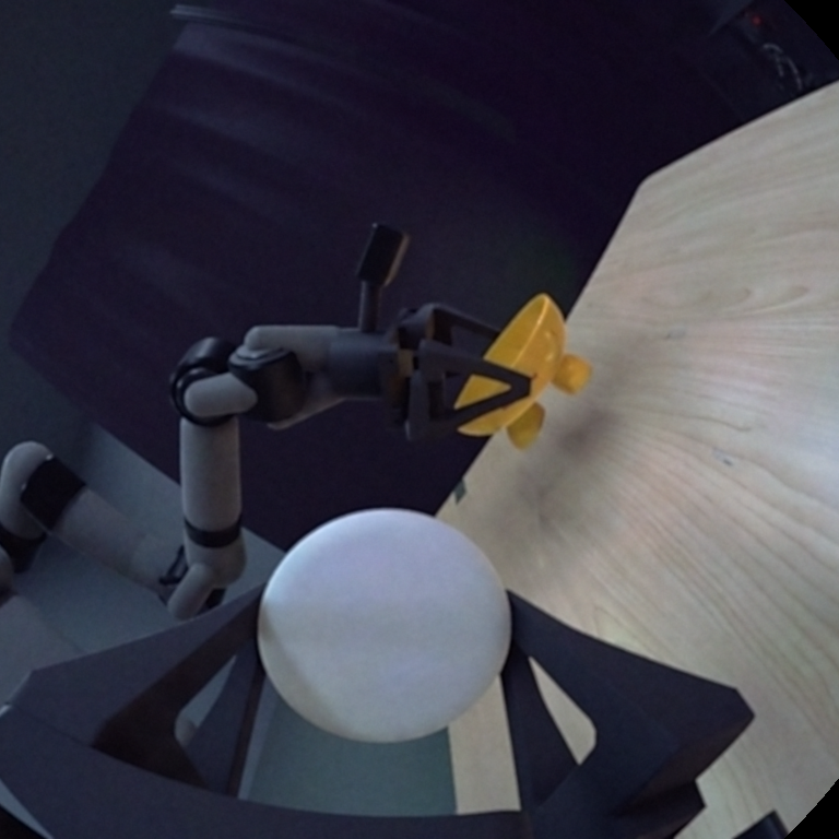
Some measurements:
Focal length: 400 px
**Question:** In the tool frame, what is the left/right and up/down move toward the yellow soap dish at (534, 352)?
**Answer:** right by 9.7 centimeters; up by 5.8 centimeters

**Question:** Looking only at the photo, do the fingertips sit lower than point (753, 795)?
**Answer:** no

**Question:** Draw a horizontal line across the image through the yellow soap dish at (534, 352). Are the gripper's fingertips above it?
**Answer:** no

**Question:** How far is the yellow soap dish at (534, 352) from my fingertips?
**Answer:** 20.0 centimeters

